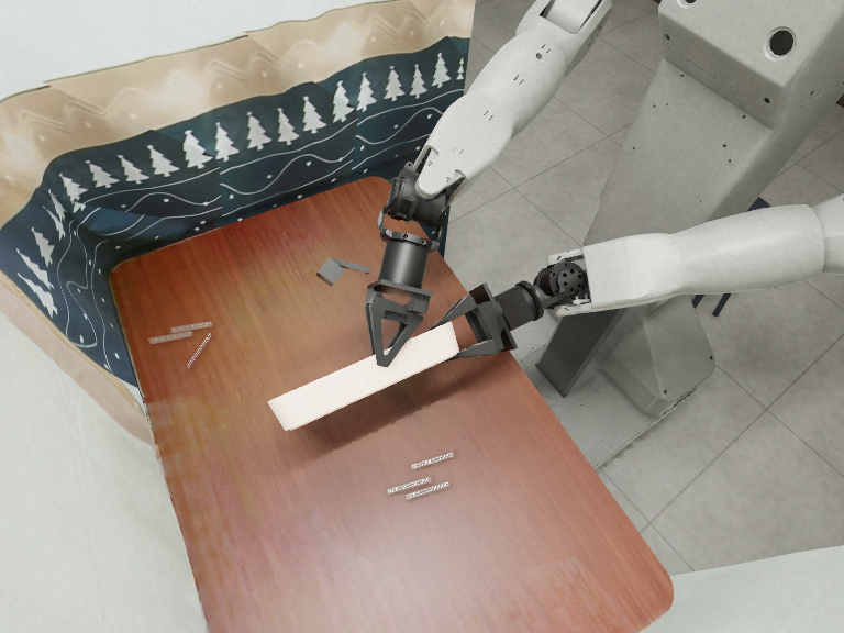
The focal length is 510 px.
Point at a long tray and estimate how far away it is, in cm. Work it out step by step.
Pixel: (436, 351)
Edge pixels: (277, 417), (455, 338)
Size in pixels = √((455 - 277)² + (417 - 338)²) = 195 px
True size ≈ 24.5 cm
Depth = focal length · true size / size in pixels = 510 · 24.5 / 195 = 64.1 cm
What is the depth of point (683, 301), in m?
1.330
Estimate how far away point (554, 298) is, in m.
0.718
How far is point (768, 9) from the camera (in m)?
0.515
